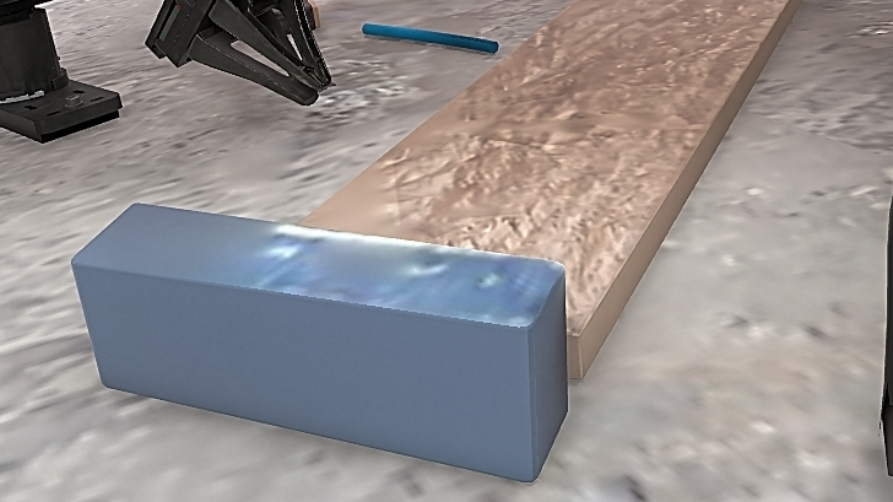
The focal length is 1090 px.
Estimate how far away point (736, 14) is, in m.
0.77
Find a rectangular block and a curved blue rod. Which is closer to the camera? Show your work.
Rectangular block: pixel (348, 339), depth ≈ 37.0 cm
Curved blue rod: pixel (417, 34), depth ≈ 89.6 cm
Comparison: 37.0 < 89.6
Answer: rectangular block
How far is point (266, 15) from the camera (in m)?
0.67
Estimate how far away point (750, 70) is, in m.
0.67
